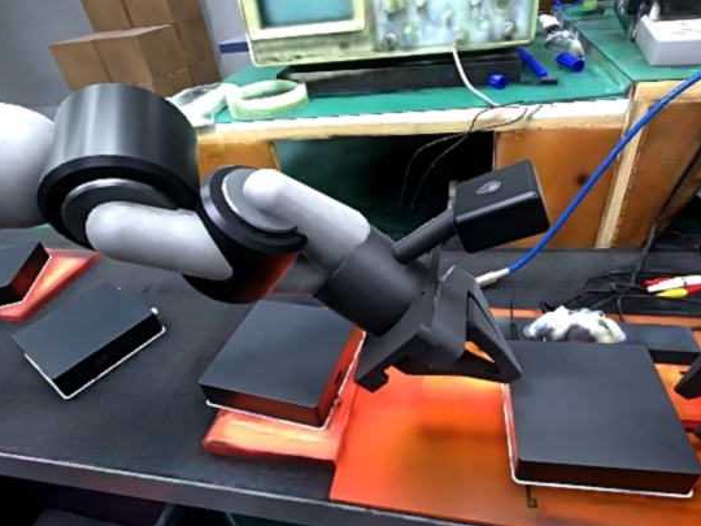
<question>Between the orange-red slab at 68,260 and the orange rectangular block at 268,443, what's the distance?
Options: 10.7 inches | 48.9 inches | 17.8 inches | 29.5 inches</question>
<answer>17.8 inches</answer>
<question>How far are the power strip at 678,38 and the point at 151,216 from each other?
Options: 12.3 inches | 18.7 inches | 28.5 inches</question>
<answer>18.7 inches</answer>
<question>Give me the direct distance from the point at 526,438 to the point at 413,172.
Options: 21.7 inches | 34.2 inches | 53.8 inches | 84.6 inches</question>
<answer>21.7 inches</answer>
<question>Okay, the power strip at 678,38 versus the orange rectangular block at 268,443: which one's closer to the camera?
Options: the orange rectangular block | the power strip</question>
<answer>the orange rectangular block</answer>
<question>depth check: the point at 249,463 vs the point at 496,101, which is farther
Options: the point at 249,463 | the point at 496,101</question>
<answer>the point at 496,101</answer>
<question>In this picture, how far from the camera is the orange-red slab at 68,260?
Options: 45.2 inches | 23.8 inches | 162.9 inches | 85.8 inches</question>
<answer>23.8 inches</answer>
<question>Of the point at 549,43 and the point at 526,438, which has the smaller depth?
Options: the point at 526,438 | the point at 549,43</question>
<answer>the point at 526,438</answer>
